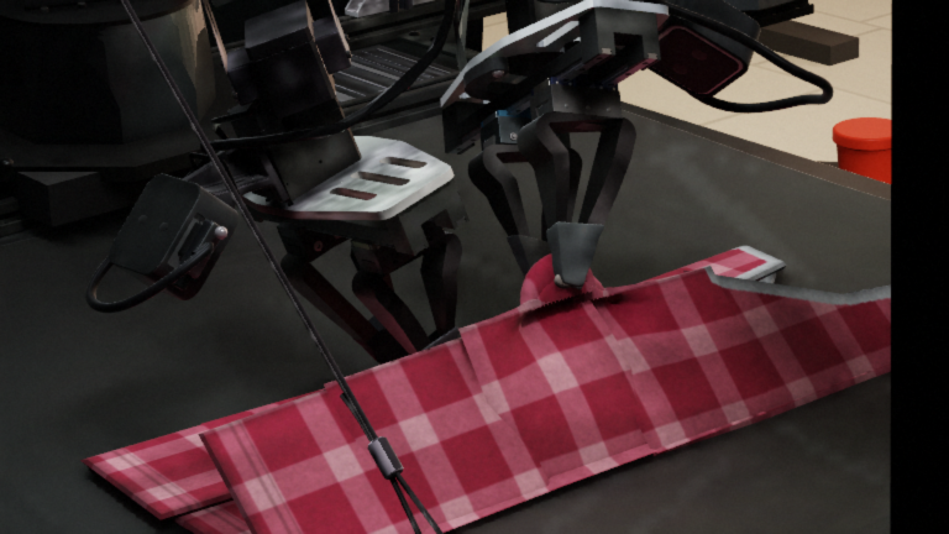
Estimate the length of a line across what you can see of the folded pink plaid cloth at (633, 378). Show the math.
Actual size ≈ 8.8 cm
Edges: (599, 280), (660, 453)
Apparent size = √((660 − 599)² + (453 − 280)²) = 183 px
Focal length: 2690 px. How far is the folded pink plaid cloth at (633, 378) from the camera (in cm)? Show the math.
Distance from the camera = focal length × actual size / apparent size = 2690 × 8.8 / 183 = 129.4 cm
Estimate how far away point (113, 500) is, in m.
1.202
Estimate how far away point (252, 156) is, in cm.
121.1
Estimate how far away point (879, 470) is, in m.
1.200
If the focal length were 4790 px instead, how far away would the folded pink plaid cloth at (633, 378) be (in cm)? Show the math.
Distance from the camera = focal length × actual size / apparent size = 4790 × 8.8 / 183 = 230.3 cm
